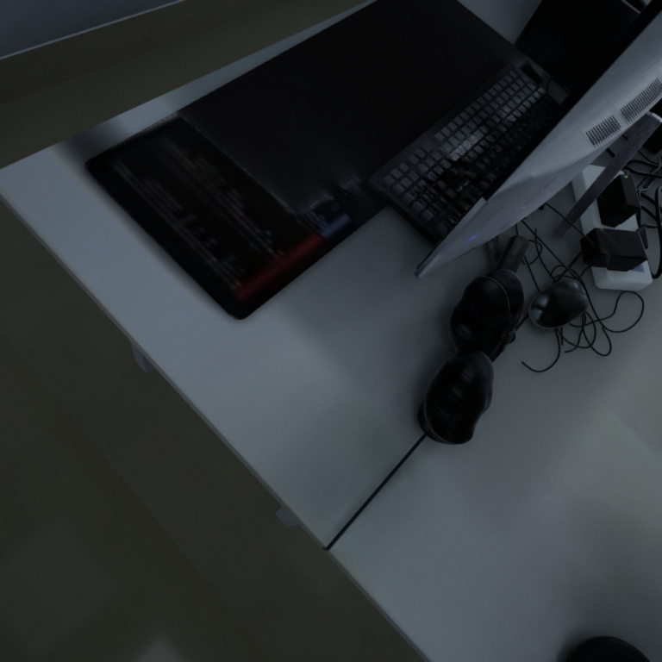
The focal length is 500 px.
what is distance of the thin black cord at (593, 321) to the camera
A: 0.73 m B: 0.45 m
A: 0.73 m
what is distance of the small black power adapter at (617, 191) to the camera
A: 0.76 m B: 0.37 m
A: 0.76 m
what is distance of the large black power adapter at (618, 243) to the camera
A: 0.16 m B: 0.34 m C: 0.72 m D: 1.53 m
C: 0.72 m
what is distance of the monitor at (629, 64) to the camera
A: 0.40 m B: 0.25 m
A: 0.40 m
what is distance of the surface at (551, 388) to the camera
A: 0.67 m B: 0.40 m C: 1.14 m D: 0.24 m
A: 0.67 m
